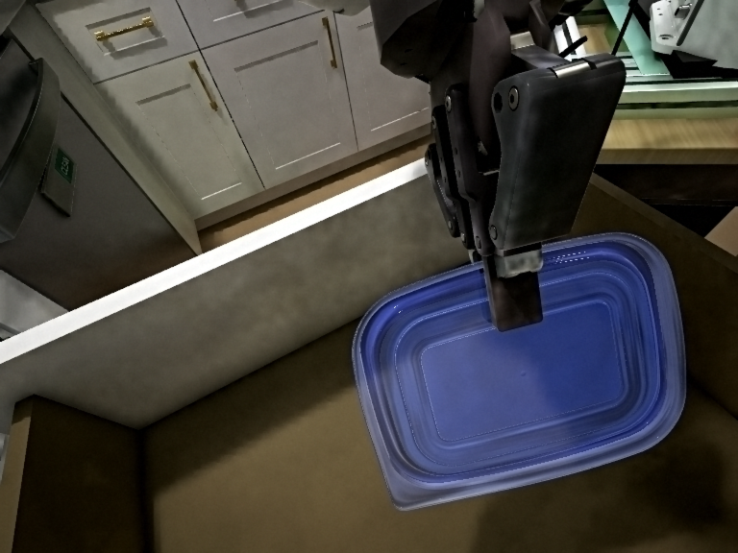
**Question:** what depth is the spot at pixel (427,23) at
**Answer:** 4.7 in

**Question:** How much farther from the camera is the spot at pixel (44,158) than the spot at pixel (638,520)?
**Answer:** 10.9 in

**Question:** Compute the norm of the vector from the spot at pixel (44,158) to the blue lid @ (514,409).
**Answer:** 27.3 in

